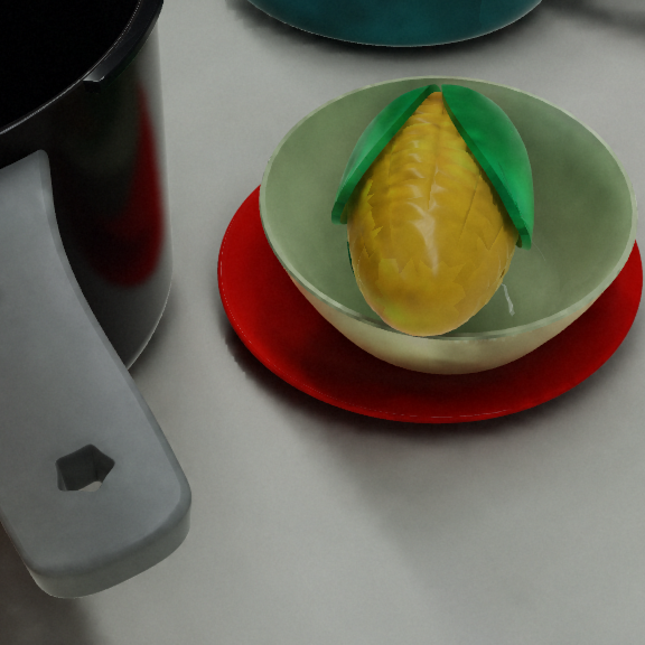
How wide do my fingers need to spread to hold the toy corn (m)? Number only.
Answer: 0.040
